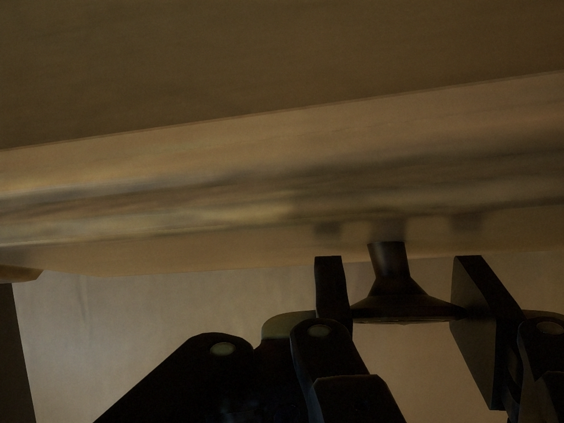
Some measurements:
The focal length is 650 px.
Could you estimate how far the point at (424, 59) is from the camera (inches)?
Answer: I'd say 8.3 inches.
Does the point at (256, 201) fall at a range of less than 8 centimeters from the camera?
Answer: no
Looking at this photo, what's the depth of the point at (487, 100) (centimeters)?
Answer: Roughly 11.0 centimeters.
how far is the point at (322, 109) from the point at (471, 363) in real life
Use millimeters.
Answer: It comes to 74 millimeters.
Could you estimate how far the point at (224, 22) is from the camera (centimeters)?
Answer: 23.9 centimeters from the camera.
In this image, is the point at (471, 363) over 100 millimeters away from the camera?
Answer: yes
